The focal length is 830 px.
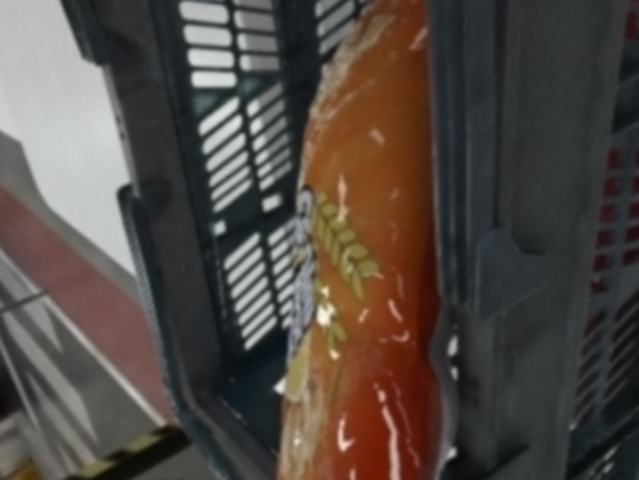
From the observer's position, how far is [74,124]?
3.034ft

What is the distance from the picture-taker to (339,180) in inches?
8.77

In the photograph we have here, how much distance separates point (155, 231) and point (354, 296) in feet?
0.536

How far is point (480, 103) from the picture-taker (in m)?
0.143

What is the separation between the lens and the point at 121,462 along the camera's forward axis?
73.17 inches

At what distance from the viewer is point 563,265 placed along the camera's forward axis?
0.185 meters

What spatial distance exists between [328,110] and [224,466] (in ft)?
0.590

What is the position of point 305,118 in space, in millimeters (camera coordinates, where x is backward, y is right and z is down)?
(-372, -6, -53)

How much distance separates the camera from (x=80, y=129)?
2.994 ft

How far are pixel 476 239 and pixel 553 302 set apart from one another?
4.1 cm

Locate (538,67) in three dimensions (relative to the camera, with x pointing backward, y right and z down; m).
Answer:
(-0.152, 0.040, -0.031)

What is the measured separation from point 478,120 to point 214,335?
0.266 metres

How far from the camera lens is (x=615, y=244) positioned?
0.210 m

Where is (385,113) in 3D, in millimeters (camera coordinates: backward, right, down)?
(-219, 17, -33)

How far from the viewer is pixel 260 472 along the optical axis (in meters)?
0.359

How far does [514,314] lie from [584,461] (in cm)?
9.6

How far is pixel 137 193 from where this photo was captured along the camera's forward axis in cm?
33.9
